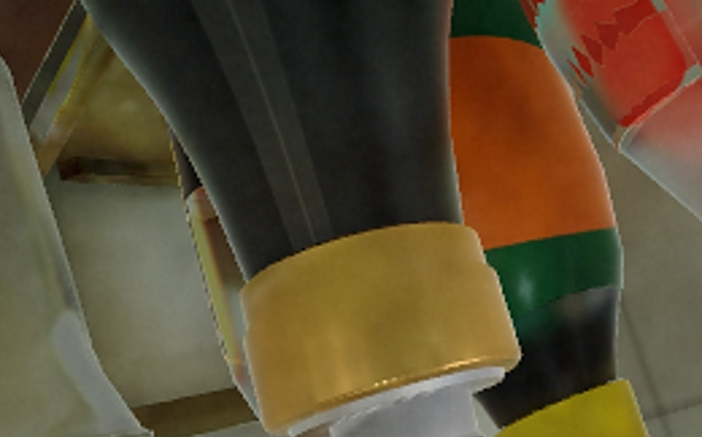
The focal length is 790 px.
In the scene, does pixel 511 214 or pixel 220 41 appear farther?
pixel 511 214

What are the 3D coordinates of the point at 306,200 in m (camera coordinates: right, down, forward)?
(-0.005, -0.002, 0.100)

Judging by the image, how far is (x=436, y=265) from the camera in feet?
0.32

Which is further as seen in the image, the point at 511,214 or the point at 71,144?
the point at 71,144

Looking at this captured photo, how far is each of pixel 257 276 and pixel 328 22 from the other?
33 millimetres

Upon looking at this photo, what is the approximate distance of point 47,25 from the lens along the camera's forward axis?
32.2 centimetres

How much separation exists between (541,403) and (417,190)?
0.431 ft

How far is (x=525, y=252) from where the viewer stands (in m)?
0.21

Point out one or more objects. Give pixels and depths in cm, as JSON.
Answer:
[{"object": "dark sauce bottle", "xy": [279, 90], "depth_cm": 10.2}]

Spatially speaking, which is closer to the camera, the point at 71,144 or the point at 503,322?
the point at 503,322

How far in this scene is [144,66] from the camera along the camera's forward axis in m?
0.12

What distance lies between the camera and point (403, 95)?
10.5 cm

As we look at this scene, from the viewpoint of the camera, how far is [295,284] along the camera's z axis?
0.10 meters

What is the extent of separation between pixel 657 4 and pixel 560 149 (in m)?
0.06

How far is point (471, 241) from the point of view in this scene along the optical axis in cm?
10.4

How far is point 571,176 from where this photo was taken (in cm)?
21.6

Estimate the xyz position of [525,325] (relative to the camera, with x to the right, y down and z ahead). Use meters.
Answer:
(0.047, 0.029, 0.211)

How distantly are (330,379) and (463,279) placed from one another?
0.067ft
